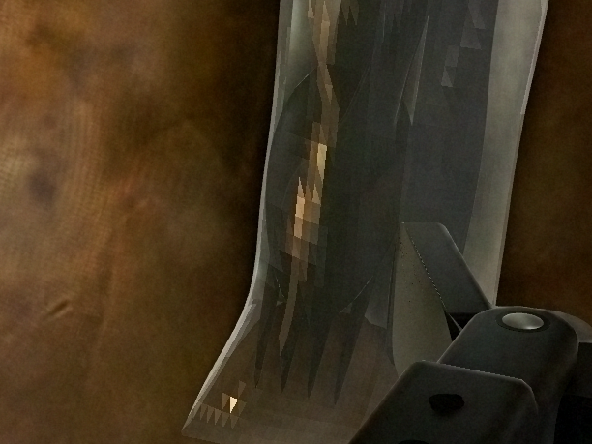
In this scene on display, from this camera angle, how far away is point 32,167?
224 millimetres

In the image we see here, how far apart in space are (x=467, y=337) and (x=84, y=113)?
4.80 inches

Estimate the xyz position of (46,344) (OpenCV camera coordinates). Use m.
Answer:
(-0.050, 0.025, 0.234)

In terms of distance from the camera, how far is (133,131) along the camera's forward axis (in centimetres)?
23.4

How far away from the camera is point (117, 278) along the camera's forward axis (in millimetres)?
240

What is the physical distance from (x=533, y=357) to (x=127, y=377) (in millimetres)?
133

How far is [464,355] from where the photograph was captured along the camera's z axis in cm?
12.2

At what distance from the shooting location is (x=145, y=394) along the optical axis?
0.24 metres

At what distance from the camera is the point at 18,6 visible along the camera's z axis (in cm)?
21.5

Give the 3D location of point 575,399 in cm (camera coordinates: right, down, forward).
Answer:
(2.9, 1.9, 12.6)

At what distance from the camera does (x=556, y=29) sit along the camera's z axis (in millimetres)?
236

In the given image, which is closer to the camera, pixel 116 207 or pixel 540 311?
pixel 540 311

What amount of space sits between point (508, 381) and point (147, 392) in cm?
14.4

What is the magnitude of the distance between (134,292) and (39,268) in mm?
21

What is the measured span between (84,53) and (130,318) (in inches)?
2.15

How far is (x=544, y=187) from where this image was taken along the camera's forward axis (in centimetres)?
24.1

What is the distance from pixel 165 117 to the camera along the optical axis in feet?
0.78

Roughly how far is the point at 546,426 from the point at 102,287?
13.7 centimetres

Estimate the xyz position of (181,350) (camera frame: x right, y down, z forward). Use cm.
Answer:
(-2.4, 2.6, 24.3)
